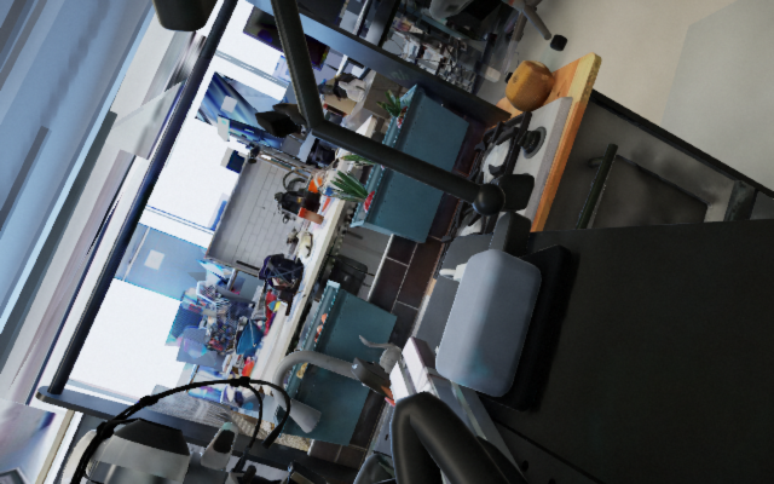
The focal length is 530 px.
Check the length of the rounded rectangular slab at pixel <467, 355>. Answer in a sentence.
The overall length of the rounded rectangular slab at pixel <467, 355> works out to 8.7 centimeters.
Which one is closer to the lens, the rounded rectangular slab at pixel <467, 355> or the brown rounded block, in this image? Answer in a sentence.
Of the rounded rectangular slab at pixel <467, 355> and the brown rounded block, the one in front from the camera's view is the rounded rectangular slab.
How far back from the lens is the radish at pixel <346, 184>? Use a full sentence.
The distance between the camera and the radish at pixel <346, 184> comes out to 92.5 centimeters.
